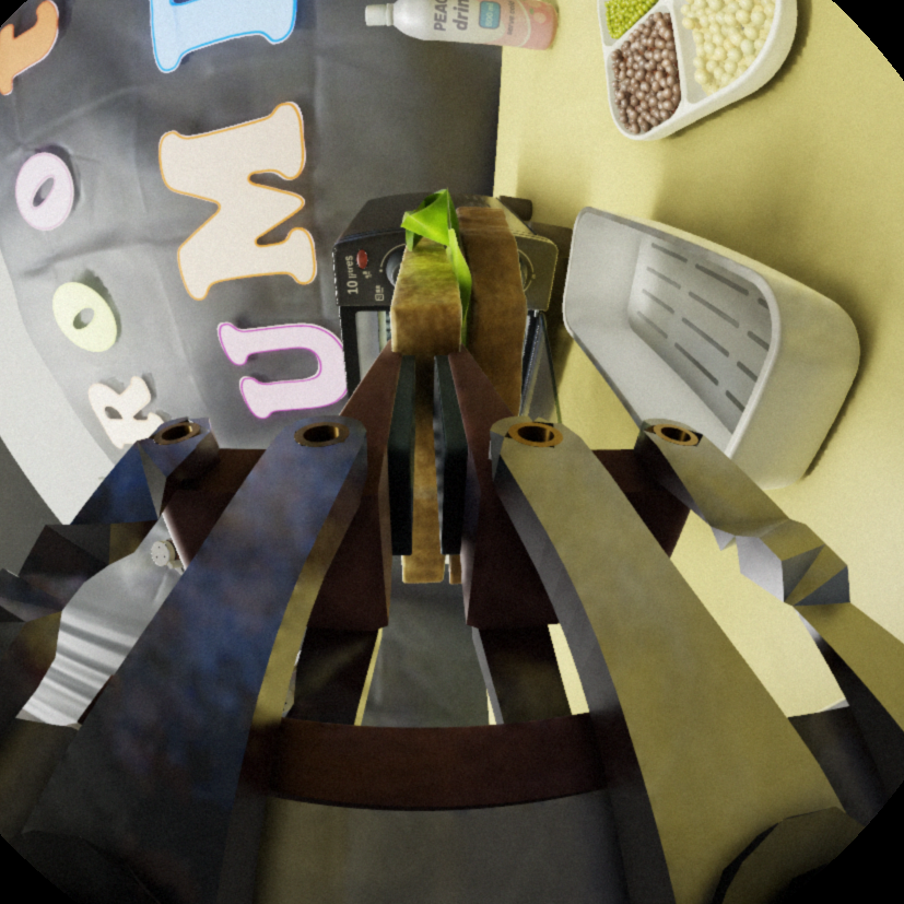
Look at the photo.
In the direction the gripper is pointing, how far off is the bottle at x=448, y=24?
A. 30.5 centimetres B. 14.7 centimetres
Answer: A
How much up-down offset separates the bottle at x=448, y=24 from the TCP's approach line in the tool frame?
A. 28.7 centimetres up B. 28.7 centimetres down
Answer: A
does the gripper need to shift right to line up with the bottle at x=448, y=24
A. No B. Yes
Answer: B
